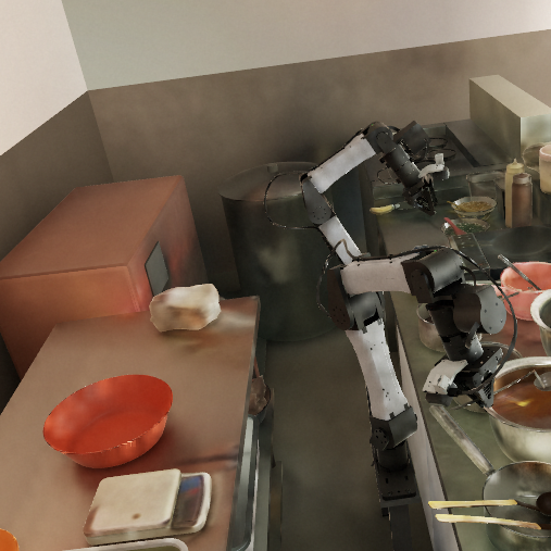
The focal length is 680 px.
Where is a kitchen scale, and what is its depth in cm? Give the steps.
Location: (112, 518)
Edges: (89, 512), (210, 497)
Size in the image = sqrt((210 - 89)^2 + (512 - 497)^2) = 122 px
Real size: about 24.2 cm
Distance = focal length * real size / size in the image = 680 * 24.2 / 122 = 134.9 cm
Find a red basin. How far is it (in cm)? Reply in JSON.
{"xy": [124, 416], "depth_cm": 171.6}
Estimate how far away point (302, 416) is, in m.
2.941
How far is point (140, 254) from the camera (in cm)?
233.0
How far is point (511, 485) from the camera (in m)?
1.318
